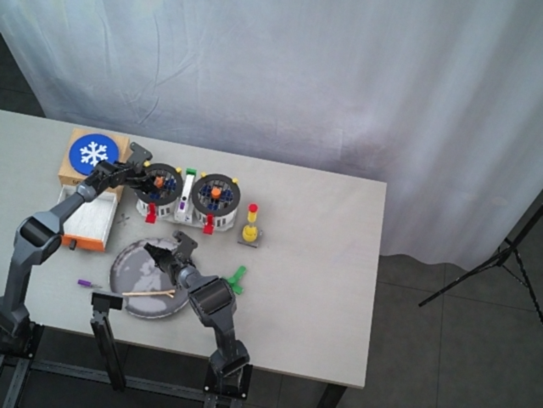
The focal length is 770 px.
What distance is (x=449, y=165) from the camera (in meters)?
2.51

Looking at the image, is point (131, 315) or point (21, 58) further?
point (21, 58)

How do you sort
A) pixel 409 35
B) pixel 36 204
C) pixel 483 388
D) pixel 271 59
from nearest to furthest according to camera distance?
pixel 409 35 → pixel 271 59 → pixel 36 204 → pixel 483 388

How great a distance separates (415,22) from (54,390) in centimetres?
138.8

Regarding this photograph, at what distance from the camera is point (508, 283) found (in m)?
3.22

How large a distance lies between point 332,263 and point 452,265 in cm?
105.1

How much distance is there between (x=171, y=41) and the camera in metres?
2.21

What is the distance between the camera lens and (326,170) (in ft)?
8.70

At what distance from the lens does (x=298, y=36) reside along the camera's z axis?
210.7 centimetres

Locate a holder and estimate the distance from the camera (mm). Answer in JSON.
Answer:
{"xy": [244, 238], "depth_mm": 2362}

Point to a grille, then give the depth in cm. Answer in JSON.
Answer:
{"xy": [214, 195], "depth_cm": 230.9}

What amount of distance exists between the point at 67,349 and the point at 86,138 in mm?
970

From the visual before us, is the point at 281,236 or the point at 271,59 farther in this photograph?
the point at 281,236

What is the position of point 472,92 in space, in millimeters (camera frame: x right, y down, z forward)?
(565, -314, 2162)

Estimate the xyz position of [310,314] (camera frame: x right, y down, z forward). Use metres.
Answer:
(0.114, 0.328, 2.275)

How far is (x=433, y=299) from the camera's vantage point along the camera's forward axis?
315.5 centimetres

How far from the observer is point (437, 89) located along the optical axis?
221.0 cm

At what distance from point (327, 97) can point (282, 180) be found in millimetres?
335

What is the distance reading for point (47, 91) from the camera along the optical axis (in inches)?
99.34
